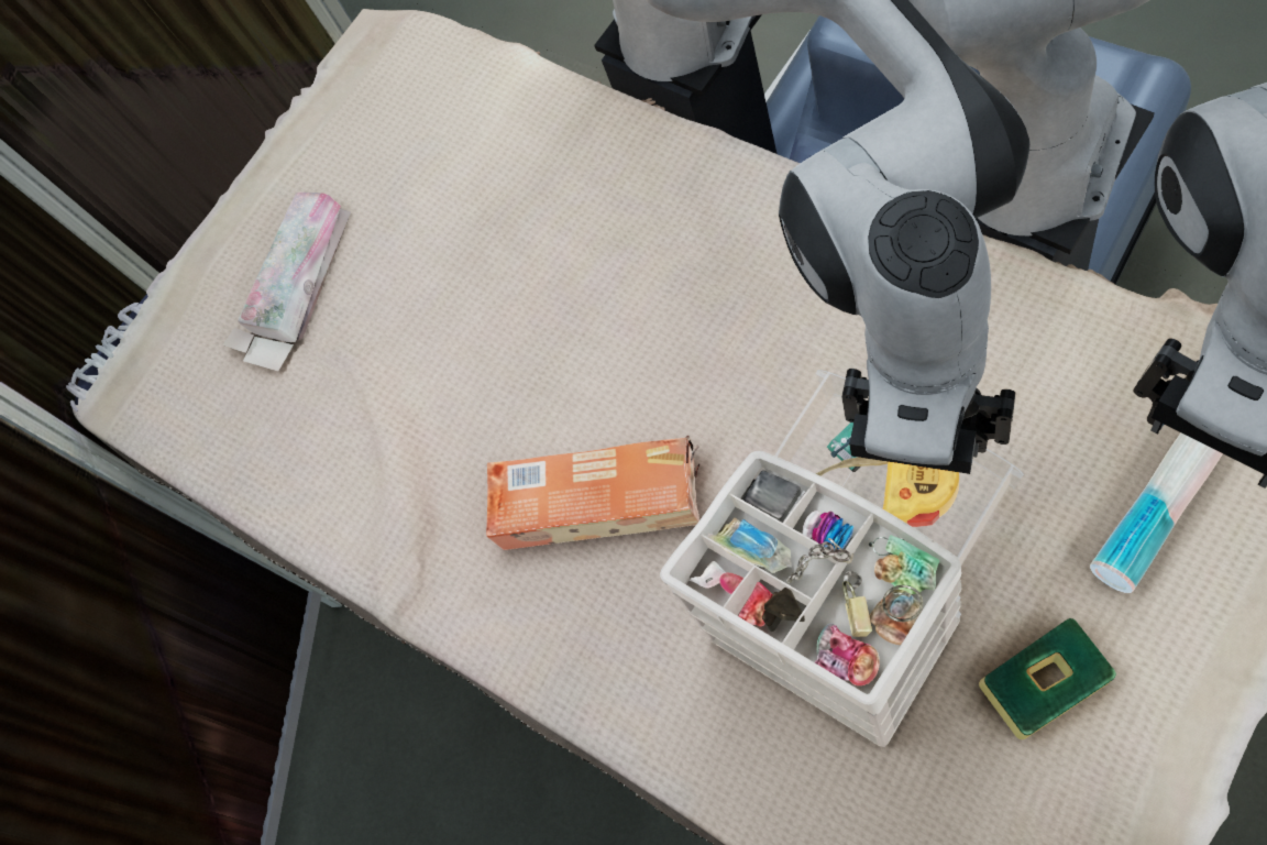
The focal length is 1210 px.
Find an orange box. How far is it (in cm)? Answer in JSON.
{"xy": [636, 481], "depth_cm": 128.0}
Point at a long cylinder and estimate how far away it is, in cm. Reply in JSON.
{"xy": [1136, 526], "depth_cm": 117.4}
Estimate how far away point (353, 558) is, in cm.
136.3
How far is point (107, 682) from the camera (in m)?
1.54
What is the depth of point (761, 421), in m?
1.34
